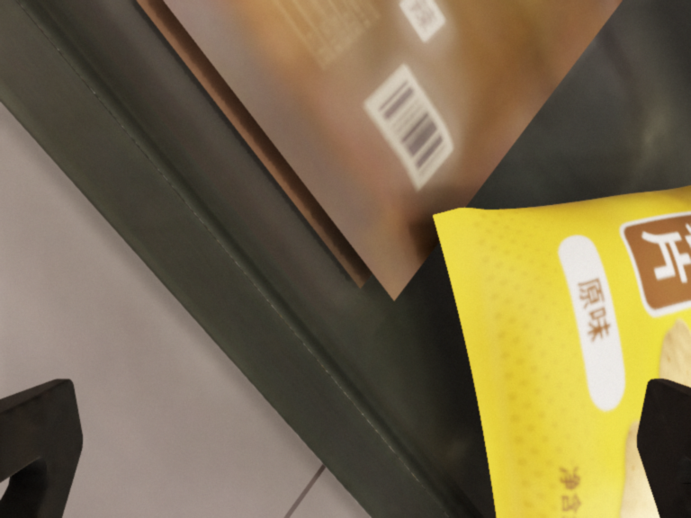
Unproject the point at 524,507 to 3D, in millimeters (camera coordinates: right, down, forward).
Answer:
(65, 90, 258)

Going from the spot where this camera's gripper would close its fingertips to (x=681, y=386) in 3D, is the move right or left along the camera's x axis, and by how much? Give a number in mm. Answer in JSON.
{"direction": "right", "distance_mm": 52}

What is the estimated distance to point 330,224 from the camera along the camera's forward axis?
0.26 meters

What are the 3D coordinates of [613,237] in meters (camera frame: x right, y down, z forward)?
(0.101, -0.008, 0.270)

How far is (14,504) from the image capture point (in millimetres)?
110

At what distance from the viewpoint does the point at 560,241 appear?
0.26 metres

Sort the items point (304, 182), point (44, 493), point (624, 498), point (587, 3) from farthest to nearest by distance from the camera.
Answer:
1. point (587, 3)
2. point (624, 498)
3. point (304, 182)
4. point (44, 493)

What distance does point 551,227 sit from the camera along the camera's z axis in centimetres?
26.3

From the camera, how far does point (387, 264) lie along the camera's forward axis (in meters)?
0.26

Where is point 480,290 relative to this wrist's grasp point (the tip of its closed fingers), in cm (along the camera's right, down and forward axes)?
(4.6, -1.6, 12.8)

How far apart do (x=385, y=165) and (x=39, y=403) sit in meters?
0.17

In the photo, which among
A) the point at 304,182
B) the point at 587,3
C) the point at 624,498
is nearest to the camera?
the point at 304,182

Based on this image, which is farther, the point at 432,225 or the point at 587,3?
the point at 587,3

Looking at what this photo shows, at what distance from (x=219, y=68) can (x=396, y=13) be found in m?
0.08

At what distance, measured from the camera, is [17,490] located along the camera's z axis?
0.366 ft

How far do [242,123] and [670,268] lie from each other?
173mm

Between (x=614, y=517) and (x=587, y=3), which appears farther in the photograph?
(x=587, y=3)

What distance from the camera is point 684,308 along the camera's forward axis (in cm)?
27.8

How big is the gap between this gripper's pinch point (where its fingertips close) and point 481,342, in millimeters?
136

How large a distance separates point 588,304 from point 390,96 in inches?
4.11

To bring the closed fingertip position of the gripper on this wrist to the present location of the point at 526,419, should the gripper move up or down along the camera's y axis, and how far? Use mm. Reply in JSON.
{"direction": "down", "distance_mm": 31}

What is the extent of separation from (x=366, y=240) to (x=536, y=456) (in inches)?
3.89

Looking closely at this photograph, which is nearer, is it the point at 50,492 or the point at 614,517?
the point at 50,492

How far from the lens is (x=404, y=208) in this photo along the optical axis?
0.26 meters

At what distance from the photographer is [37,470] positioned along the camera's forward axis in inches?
4.44

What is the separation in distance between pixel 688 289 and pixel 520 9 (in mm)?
137

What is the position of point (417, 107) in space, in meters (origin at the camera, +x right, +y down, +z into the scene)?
(0.026, -0.056, 0.264)
